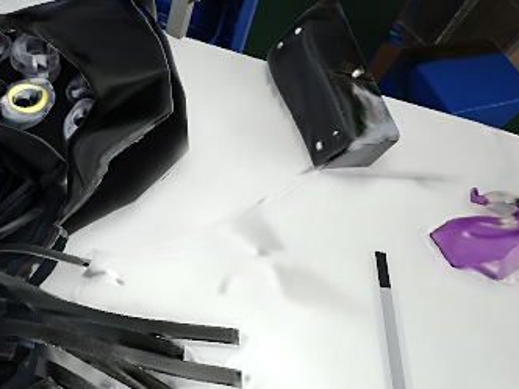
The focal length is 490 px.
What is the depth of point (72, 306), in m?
0.625
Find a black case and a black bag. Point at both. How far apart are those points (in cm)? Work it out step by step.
Black case: at (310, 53), depth ≈ 90.4 cm
Black bag: at (130, 136), depth ≈ 70.9 cm
Offset across the image ≈ 33.5 cm
Depth offset = 90.4 - 70.9 = 19.5 cm
Total distance = √(offset across the image² + depth offset²) = √(33.5² + 19.5²) = 38.8 cm
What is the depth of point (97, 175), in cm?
67.9
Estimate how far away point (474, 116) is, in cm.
139.3
